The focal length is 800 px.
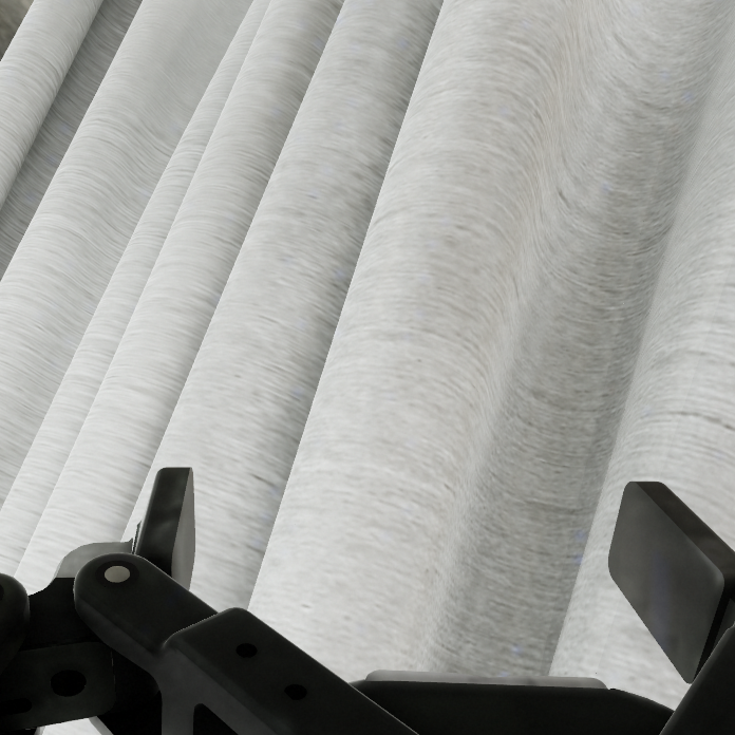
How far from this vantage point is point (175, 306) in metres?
0.397

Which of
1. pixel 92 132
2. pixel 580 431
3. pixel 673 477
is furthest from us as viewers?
pixel 92 132

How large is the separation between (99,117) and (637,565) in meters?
0.547

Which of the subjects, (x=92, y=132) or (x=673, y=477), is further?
(x=92, y=132)

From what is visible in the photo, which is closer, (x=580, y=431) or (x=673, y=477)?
(x=673, y=477)

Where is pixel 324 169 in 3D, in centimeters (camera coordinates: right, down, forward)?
(-2.1, -8.6, 36.7)

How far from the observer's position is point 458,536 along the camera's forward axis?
0.958ft

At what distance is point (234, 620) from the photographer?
94mm

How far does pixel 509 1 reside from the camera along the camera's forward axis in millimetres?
341

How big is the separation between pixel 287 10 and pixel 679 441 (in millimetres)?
349

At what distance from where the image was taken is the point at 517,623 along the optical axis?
30.6cm

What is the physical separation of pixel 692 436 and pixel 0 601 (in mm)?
207

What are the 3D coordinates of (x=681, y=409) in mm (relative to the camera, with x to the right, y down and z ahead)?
(93, 14, 257)

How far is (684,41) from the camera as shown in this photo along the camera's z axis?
0.414m

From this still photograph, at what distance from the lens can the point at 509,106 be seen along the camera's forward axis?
322 mm

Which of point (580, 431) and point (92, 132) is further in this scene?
point (92, 132)

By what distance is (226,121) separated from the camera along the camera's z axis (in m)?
0.453

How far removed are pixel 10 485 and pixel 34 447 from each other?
92mm

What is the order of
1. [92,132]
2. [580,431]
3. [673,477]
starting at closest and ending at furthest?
[673,477] < [580,431] < [92,132]

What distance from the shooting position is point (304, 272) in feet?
1.147

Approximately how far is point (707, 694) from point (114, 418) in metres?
0.323

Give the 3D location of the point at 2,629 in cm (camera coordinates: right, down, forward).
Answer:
(-4.8, 3.4, 9.7)

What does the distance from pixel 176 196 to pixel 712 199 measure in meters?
0.312
